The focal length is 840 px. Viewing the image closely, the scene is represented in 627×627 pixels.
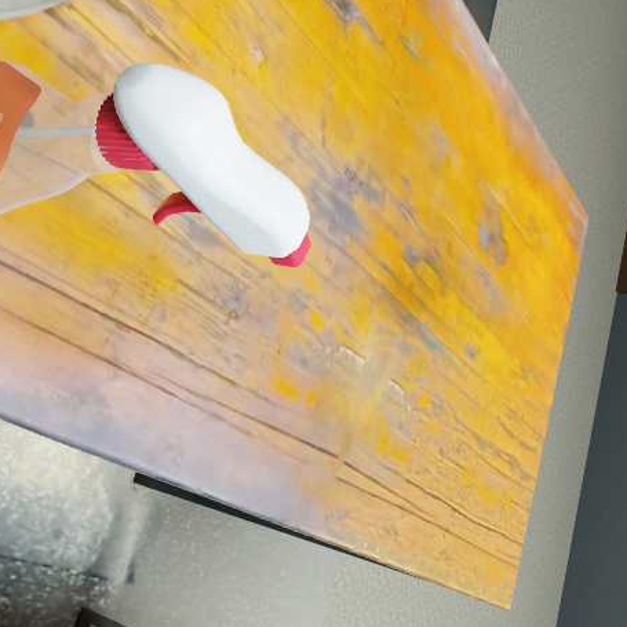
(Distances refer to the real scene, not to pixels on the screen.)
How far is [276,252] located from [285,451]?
1.451ft

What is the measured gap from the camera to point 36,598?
56.84 inches

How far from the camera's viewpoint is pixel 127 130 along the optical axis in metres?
0.299

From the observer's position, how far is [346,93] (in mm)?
786

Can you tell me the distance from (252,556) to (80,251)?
5.109 feet

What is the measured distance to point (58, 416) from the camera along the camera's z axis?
53.3cm

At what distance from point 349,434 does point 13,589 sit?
84.7cm

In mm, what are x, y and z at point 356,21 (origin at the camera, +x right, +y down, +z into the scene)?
(39, -274, 789)

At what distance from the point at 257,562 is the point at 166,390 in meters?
1.468

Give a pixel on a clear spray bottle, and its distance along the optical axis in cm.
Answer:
[0, 163], 33.6 cm

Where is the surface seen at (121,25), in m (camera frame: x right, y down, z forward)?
(-0.128, -0.194, 0.545)

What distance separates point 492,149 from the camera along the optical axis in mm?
1077

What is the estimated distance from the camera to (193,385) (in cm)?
64.2

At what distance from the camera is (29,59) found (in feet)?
1.590

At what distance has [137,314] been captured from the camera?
58.4 cm
